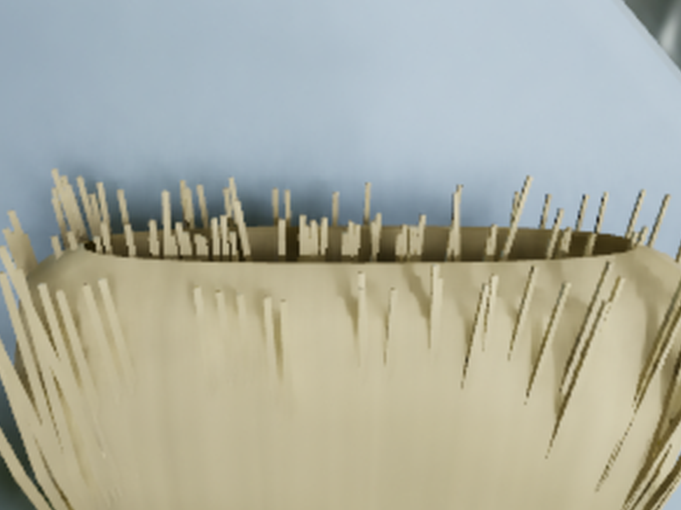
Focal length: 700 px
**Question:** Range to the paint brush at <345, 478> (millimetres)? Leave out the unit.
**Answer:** 56

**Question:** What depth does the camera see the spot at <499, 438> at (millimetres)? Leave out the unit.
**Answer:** 54

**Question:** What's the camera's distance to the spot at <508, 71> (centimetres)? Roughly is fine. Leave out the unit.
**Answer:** 9

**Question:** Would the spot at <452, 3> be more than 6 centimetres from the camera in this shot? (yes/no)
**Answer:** Yes

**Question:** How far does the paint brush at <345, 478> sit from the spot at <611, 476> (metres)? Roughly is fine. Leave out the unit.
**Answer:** 0.02

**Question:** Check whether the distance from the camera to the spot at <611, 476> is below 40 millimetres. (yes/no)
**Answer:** No

